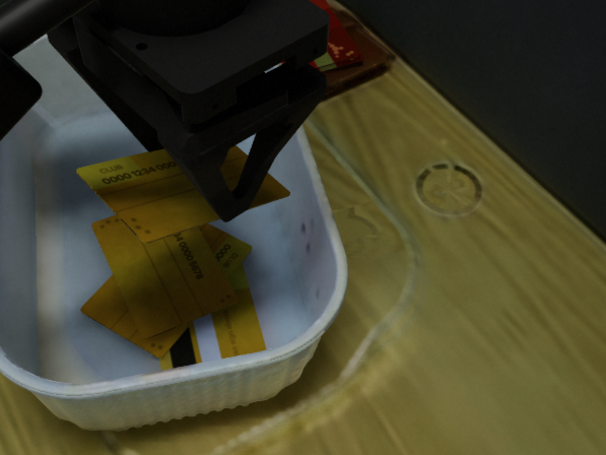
Could you work out the distance between the yellow credit card @ (120, 318) and the spot at pixel (252, 295)?

72 mm

depth check: the yellow credit card @ (120, 318) beyond the spot at pixel (303, 111)?

yes

what is distance of the spot at pixel (318, 43) to the camera

261 mm

From the camera's point of view, is the spot at pixel (52, 264) or the spot at pixel (96, 415) farther away?

the spot at pixel (52, 264)

Give an estimate of the distance between the spot at pixel (318, 43) and the spot at pixel (131, 142).

248 mm

Does the spot at pixel (131, 142) appear closer to the camera than the spot at pixel (313, 236) in this picture?

no

distance camera the spot at pixel (252, 295)

408 mm

How long would a straight line from the spot at pixel (52, 264) to the spot at pixel (313, 236) be?

151 mm

